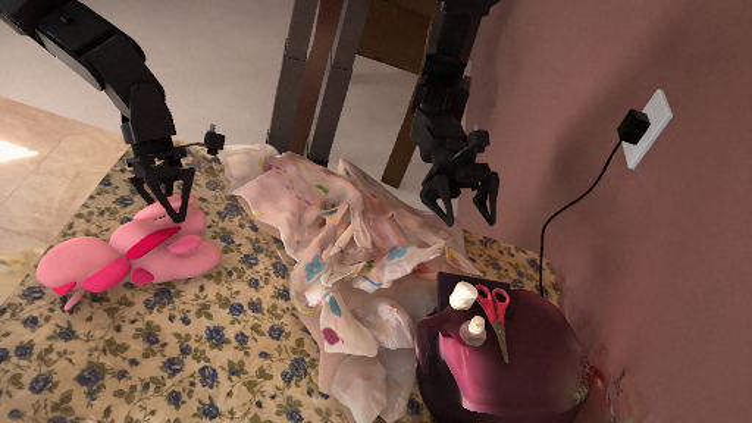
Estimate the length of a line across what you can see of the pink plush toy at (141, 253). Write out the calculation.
Real span ≈ 23.1 cm
Endpoints: (53, 290), (205, 227)
Apparent span = √((205 - 53)² + (290 - 227)²) = 165 px
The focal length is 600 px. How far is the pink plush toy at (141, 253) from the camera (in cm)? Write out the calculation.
Distance from the camera = focal length × real span / apparent span = 600 × 23.1 / 165 = 84.0 cm
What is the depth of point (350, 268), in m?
0.893
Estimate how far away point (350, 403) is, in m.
0.770
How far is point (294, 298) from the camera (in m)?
0.851
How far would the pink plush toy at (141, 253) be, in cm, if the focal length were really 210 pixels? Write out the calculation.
Distance from the camera = focal length × real span / apparent span = 210 × 23.1 / 165 = 29.4 cm
